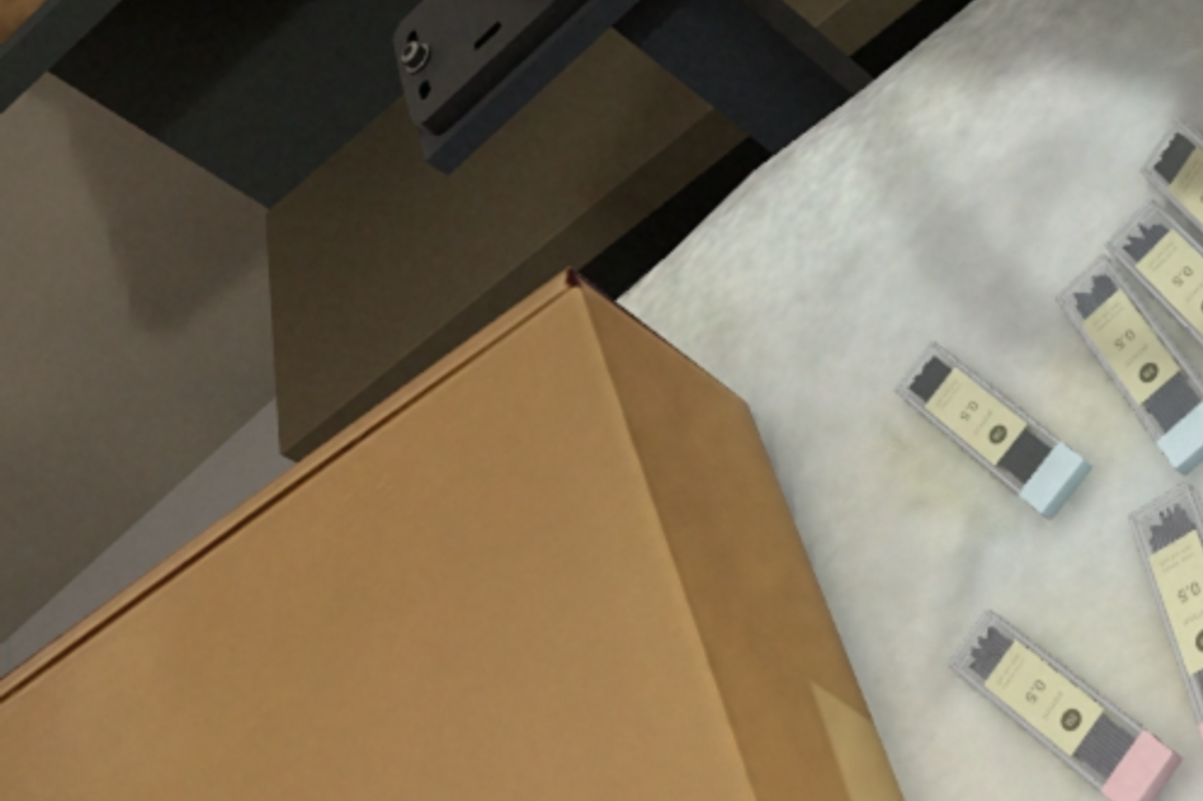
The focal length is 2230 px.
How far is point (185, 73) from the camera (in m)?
1.846
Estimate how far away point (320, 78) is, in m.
1.876
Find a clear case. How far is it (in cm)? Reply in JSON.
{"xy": [1187, 405], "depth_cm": 56.2}
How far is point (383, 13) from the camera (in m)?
1.841
